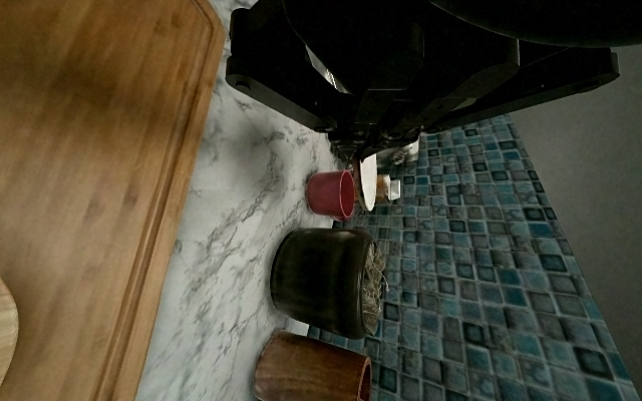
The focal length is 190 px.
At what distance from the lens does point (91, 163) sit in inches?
4.79

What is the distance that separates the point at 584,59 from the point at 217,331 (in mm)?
328

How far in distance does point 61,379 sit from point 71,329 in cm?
2.7

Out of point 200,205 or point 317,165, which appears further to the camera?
point 317,165

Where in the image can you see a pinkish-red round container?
(331, 187)

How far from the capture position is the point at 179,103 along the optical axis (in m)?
0.170

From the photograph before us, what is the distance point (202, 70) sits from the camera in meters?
0.187

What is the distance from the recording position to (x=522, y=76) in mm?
71

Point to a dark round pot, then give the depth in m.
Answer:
(312, 256), 0.278 m

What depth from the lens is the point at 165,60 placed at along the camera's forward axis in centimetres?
15.9

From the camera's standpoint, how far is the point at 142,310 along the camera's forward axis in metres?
0.144

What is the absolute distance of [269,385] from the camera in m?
0.249

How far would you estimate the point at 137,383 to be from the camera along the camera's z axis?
0.141m

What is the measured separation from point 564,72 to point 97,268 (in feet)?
0.836

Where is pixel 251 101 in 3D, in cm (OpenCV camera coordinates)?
(-10.0, -14.2, 26.9)

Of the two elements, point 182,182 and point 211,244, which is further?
point 211,244

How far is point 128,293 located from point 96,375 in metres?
0.049

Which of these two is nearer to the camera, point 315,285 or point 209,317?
point 209,317

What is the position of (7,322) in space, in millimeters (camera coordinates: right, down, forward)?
(-139, 54, 83)
